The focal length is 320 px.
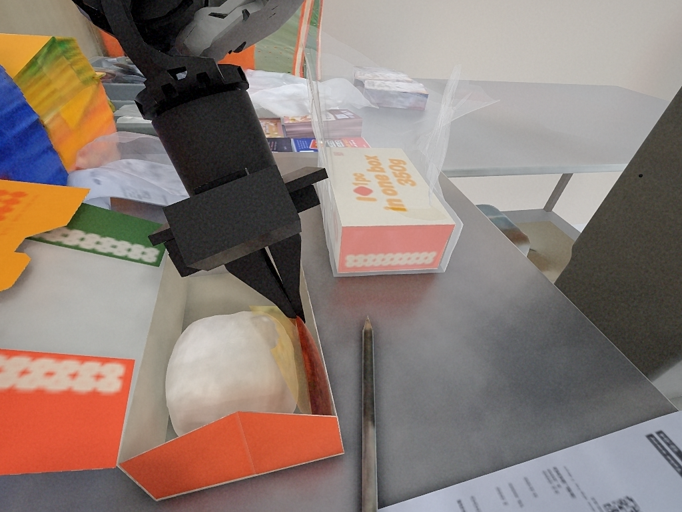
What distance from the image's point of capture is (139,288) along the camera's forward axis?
0.20 m

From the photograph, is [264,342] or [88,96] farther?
[88,96]

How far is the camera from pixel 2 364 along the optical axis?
138mm

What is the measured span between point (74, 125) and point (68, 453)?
377mm

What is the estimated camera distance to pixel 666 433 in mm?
212

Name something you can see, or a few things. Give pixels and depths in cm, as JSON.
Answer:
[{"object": "sauce packet", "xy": [305, 356], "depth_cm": 20.2}, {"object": "dark pencil", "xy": [367, 420], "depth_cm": 20.1}]

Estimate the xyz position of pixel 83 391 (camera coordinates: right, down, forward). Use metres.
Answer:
(-0.117, 0.062, 0.145)

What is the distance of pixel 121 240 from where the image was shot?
22.1 cm

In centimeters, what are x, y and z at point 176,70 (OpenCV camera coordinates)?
(-7.7, -8.7, 15.0)

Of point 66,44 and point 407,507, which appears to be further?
point 66,44

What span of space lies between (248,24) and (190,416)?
22.6cm

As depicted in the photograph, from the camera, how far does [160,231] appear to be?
17.1 centimetres

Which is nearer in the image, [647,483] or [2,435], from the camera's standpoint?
[2,435]

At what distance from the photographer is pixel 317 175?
0.601 feet

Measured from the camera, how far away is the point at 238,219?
0.369ft

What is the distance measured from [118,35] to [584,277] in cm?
54.5

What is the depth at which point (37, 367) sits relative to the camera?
0.470 feet

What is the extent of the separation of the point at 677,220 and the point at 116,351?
20.06 inches
